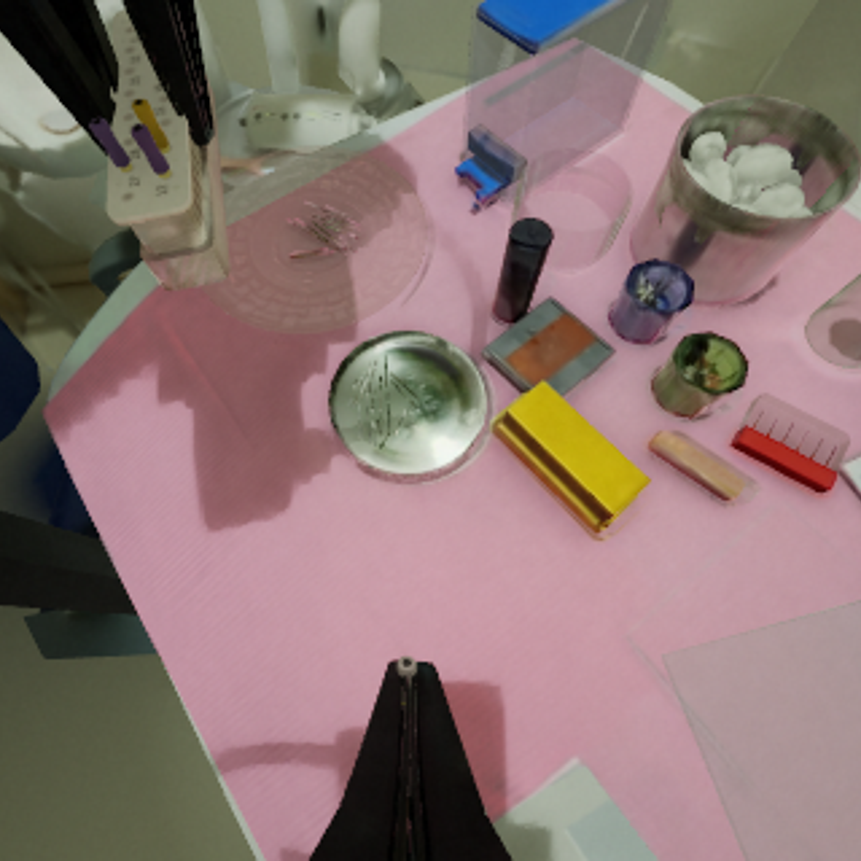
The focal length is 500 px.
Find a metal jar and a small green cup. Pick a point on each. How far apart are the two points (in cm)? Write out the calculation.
Metal jar: at (730, 267), depth ≈ 23.0 cm
Small green cup: at (671, 386), depth ≈ 22.1 cm
Difference across the image ≈ 6.4 cm
Depth difference = 23.0 - 22.1 = 0.9 cm
Distance = √(difference across the image² + depth difference²) = √(6.4² + 0.9²) = 6.5 cm
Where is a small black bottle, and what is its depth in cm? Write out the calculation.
Pixel: (515, 291)
Edge pixels: (502, 319), (536, 218)
Size in the image = √((536 - 502)² + (319 - 218)²) = 107 px
Actual size ≈ 5.1 cm
Distance = focal length · actual size / size in the image = 500 · 5.1 / 107 = 23.8 cm
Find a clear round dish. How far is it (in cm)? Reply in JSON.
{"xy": [278, 181], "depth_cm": 29.2}
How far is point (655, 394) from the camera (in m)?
0.235
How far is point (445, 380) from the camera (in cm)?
24.4
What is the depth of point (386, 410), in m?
0.239
